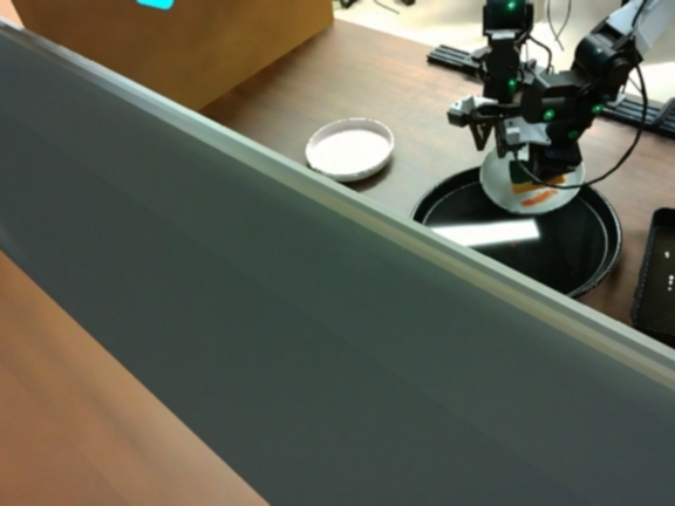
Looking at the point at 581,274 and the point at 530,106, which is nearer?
the point at 530,106

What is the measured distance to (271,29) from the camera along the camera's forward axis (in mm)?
1658

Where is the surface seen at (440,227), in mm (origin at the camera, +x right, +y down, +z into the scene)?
(187, -46, 1192)

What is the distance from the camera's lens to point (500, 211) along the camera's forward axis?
1.197m

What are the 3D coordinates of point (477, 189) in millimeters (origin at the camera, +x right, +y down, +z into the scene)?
(268, -122, 1249)

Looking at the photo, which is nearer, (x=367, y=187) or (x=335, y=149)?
(x=367, y=187)

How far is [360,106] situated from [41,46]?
2.270 ft

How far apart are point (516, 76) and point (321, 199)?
61.1 centimetres

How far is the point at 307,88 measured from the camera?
159.8 cm

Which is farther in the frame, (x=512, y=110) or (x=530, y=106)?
(x=512, y=110)

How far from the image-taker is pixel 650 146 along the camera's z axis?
1262 mm

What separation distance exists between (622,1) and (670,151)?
294 mm

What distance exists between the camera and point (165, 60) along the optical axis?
146.7 centimetres

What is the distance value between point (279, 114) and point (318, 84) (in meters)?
0.139

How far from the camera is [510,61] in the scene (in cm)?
108.5

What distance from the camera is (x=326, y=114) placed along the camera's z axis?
1508mm

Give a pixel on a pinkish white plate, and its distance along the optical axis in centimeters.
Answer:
[345,151], 138.0 centimeters

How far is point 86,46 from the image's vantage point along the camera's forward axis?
1313 millimetres
